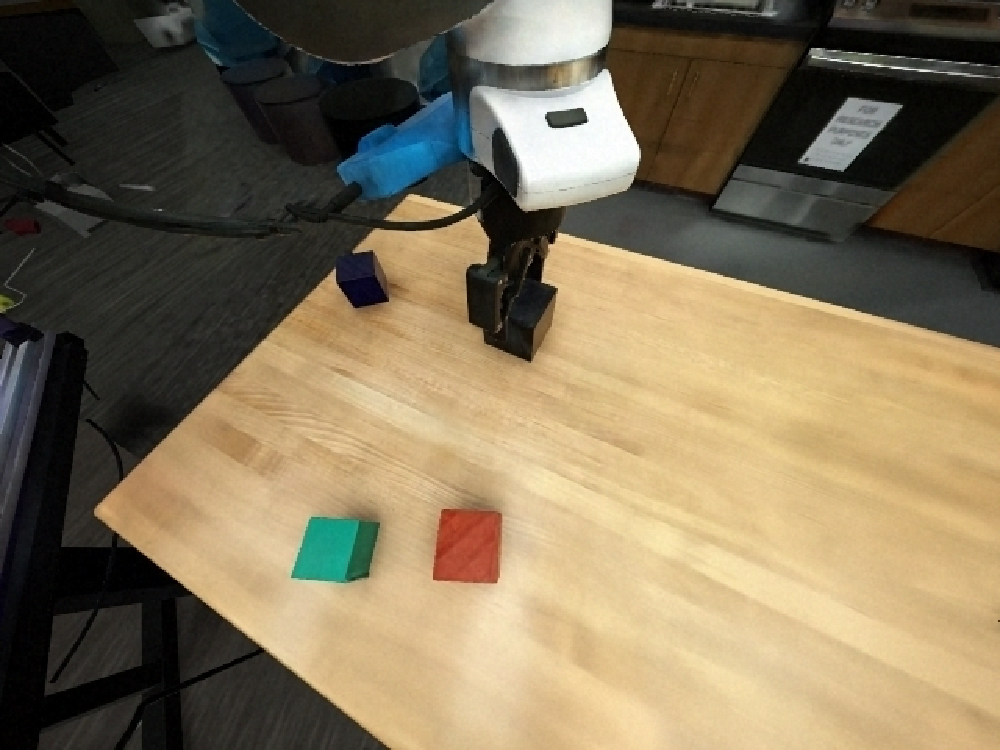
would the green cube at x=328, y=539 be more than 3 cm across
Yes.
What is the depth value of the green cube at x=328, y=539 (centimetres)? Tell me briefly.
Approximately 24.7 cm.
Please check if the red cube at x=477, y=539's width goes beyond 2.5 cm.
Yes.
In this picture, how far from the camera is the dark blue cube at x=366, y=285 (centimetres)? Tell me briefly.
Roughly 39.5 cm from the viewpoint.
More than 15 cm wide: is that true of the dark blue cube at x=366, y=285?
No.
